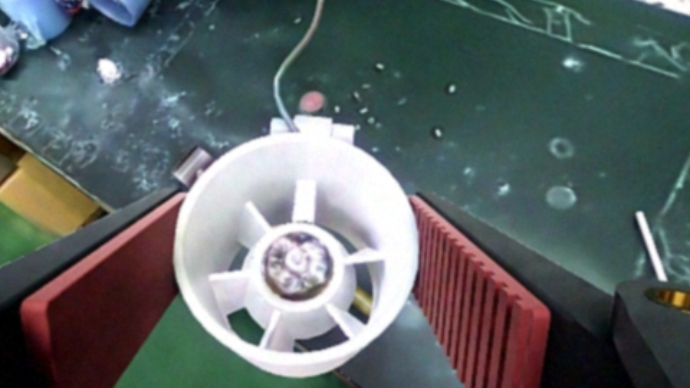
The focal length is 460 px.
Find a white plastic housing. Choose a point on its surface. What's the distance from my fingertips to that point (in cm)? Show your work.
Where the fingertips would meet: pixel (298, 230), depth: about 12.5 cm
White plastic housing: pixel (304, 181), depth: about 13.3 cm
Ahead = object depth - fingertip depth = 13.3 - 12.5 = 0.8 cm
Right of the fingertips: about 0.1 cm
Down from the fingertips: about -1.4 cm
Distance = sqrt(ahead^2 + right^2 + down^2) = sqrt(0.8^2 + 0.1^2 + (-1.4)^2) = 1.6 cm
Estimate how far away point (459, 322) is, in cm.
7.7
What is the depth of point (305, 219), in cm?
12.9
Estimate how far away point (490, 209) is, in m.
0.318
